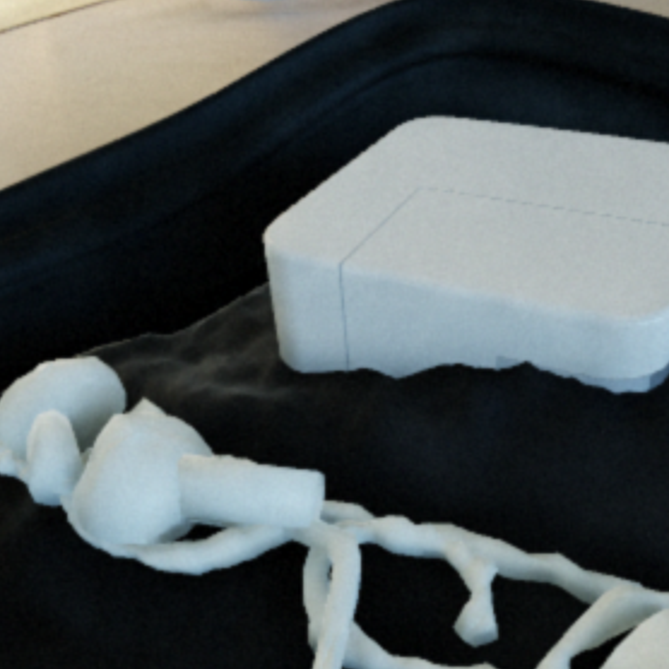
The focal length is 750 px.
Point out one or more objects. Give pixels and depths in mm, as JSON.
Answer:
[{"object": "white charger block", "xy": [376, 253], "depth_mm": 73}, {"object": "white earphones", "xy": [135, 465], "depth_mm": 62}]

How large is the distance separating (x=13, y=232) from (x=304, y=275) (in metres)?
0.055

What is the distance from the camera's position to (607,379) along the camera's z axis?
0.209 ft

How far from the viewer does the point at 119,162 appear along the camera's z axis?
0.116 m

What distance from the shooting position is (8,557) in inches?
2.75

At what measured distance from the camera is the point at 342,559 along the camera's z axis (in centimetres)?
5.6

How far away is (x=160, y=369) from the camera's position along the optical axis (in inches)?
3.65

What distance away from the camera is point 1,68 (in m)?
0.313

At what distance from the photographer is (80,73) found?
28.6 centimetres

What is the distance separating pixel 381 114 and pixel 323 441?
0.079m

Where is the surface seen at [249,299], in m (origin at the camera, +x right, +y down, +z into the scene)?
(-0.012, -0.005, 0.108)

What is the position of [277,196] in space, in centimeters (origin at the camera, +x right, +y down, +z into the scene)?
(-1.0, -2.4, 12.9)

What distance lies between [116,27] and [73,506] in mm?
364

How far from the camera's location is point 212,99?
125mm
